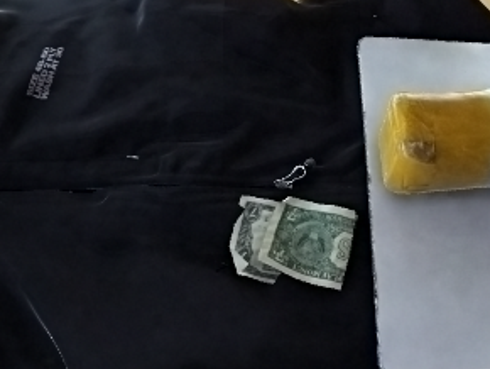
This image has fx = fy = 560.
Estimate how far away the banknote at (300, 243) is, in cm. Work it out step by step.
True span ≈ 8.9 cm
Endpoints: (233, 230), (349, 253)
Span in the image = √((349 - 233)² + (253 - 230)²) = 118 px
Distance = focal length × true span / span in the image = 560 × 8.9 / 118 = 42.2 cm
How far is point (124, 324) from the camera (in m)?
0.362
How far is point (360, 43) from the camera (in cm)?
49.9
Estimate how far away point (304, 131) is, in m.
0.468
